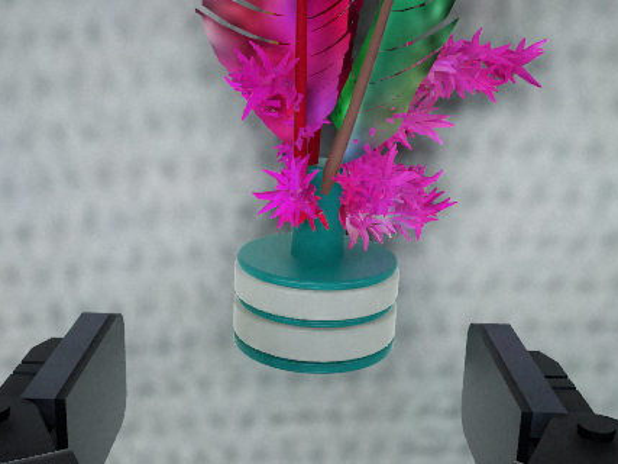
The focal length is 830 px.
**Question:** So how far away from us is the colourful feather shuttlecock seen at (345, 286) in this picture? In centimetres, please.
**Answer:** About 17.2cm

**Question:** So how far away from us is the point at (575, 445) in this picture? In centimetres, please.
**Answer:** About 10.7cm

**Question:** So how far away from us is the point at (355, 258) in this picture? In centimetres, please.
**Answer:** About 18.6cm

